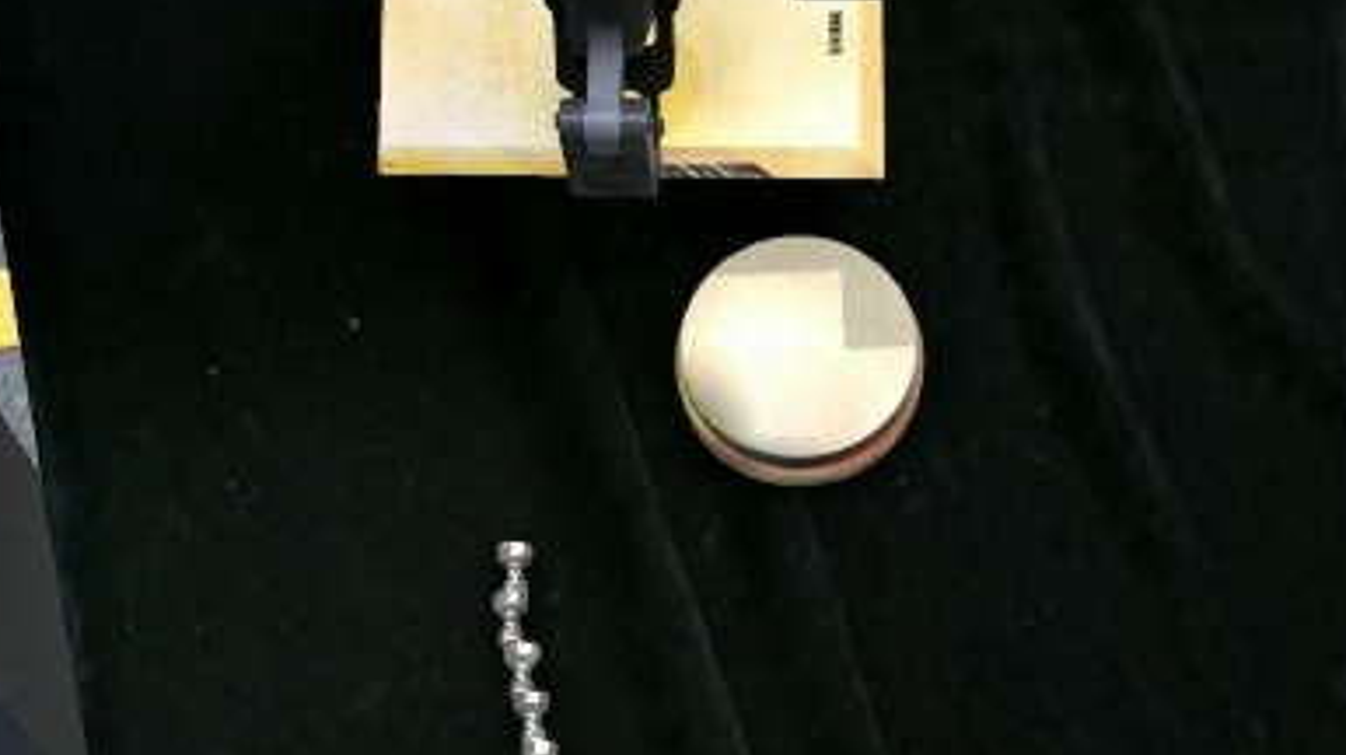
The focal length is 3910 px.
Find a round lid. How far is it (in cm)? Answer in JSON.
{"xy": [767, 347], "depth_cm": 119.7}
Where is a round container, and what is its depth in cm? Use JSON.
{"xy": [760, 470], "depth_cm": 119.7}
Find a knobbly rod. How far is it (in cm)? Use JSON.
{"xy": [533, 704], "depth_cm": 118.4}
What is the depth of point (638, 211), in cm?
124.6
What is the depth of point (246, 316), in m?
1.252
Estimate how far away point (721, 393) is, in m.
1.194
